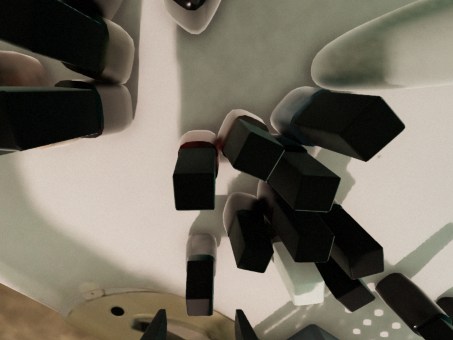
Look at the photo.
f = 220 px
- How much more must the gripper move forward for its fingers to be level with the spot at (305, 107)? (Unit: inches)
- approximately 1.5 in
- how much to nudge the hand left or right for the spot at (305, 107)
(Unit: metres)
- 0.053 m right
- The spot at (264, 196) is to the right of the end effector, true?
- yes
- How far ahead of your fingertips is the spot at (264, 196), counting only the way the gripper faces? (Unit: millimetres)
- approximately 52 mm
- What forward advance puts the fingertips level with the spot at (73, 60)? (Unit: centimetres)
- approximately 1.7 cm
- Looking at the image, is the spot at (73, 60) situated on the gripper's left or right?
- left
